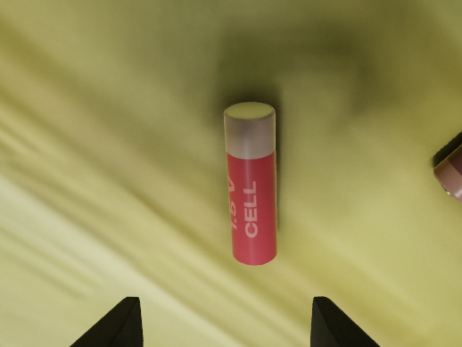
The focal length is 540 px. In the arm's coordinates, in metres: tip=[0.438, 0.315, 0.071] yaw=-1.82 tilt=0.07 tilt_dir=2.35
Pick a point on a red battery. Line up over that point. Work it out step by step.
Red battery: at (251, 133)
Where the gripper would land: (233, 196)
Offset right in the image ≈ 0.006 m
Offset up in the image ≈ 0.022 m
Image right, in the arm's axes = (cos(yaw), sin(yaw)) = (cos(-1.82), sin(-1.82)) = (-0.247, -0.969)
Image up, in the arm's axes = (-sin(yaw), cos(yaw)) = (0.969, -0.247)
Move = offset right · image right + offset up · image up = 0.006 · (-0.247, -0.969) + 0.022 · (0.969, -0.247) = (0.020, -0.011) m
Goal = tip + move = (0.438, 0.315) + (0.020, -0.011) = (0.458, 0.304) m
Distance to move = √(0.020² + (-0.011)²) = 0.023 m
Lined up to begin with (within 0.02 m)? 0.023 ≥ 0.02, so no
